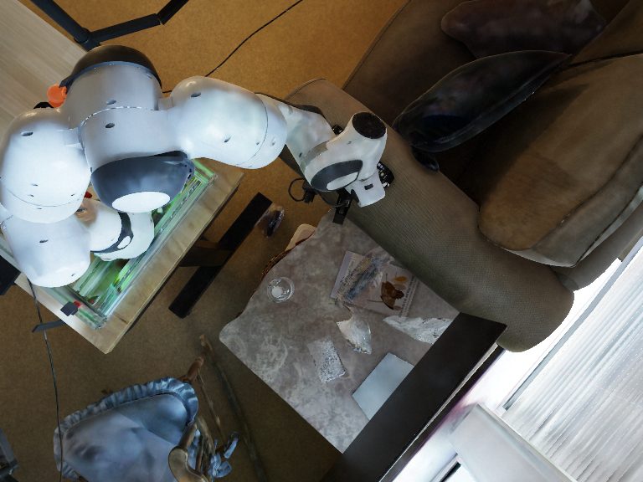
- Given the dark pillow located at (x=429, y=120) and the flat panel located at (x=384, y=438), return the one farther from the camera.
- the dark pillow
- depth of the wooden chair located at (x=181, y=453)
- approximately 1123 mm
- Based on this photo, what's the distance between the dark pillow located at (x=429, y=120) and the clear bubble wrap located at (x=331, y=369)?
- approximately 758 mm
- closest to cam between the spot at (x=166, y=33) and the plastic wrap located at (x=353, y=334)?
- the plastic wrap located at (x=353, y=334)
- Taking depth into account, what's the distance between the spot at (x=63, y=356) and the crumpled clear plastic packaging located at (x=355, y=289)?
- approximately 1401 mm
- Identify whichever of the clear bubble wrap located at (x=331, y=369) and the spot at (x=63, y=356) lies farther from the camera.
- the spot at (x=63, y=356)
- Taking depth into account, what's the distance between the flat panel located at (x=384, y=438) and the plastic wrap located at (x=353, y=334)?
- approximately 311 mm
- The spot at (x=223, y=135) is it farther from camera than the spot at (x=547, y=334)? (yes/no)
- no
